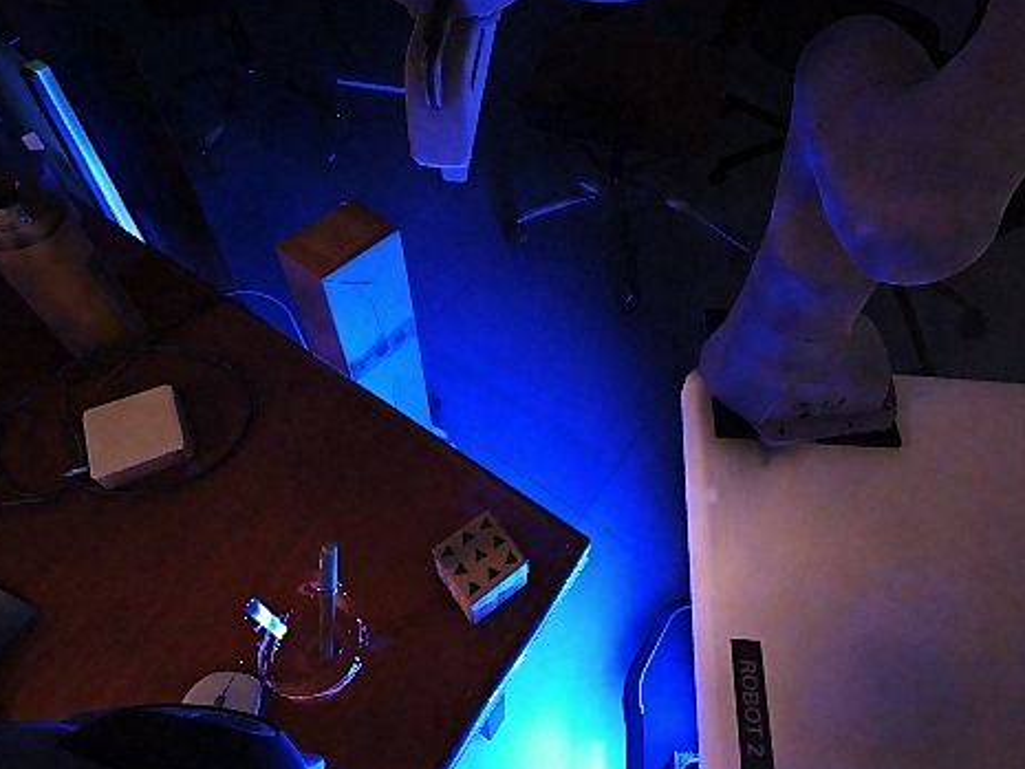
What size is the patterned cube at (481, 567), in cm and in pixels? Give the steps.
Actual size: about 7.1 cm
Edge pixels: (455, 533), (505, 599)
Apparent size = sqrt((505 - 455)^2 + (599 - 533)^2) = 83 px
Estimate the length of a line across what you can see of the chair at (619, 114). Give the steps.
Actual size: about 45.6 cm
Edge pixels: (520, 112), (718, 117)
Apparent size = sqrt((718 - 520)^2 + (117 - 112)^2) = 198 px
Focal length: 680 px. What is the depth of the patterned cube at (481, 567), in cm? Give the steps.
Depth = focal length * actual size / apparent size = 680 * 7.1 / 83 = 58.2 cm
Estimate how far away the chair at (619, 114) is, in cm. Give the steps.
Depth = focal length * actual size / apparent size = 680 * 45.6 / 198 = 156.6 cm
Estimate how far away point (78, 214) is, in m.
0.81
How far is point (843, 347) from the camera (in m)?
0.68
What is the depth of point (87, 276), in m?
0.63
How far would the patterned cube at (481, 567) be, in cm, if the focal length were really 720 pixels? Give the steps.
Depth = focal length * actual size / apparent size = 720 * 7.1 / 83 = 61.6 cm
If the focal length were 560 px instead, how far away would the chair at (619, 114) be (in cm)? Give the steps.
Depth = focal length * actual size / apparent size = 560 * 45.6 / 198 = 129.0 cm
